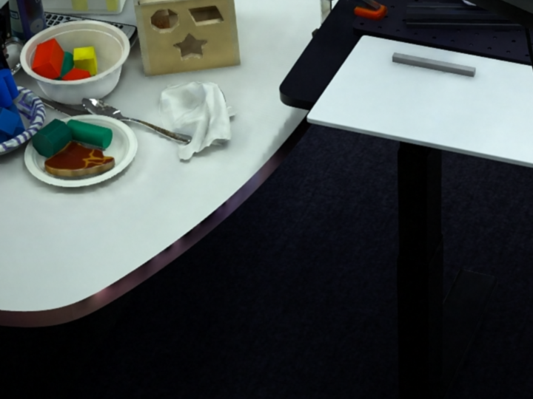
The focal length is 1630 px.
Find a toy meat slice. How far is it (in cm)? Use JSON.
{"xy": [65, 162], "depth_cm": 219.7}
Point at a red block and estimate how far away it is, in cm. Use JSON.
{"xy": [51, 53], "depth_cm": 231.0}
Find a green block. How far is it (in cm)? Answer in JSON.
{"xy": [42, 141], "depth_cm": 220.8}
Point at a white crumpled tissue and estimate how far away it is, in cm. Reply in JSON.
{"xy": [197, 111], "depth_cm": 225.9}
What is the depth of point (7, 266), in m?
2.07
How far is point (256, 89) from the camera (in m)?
2.34
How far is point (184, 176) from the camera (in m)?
2.19
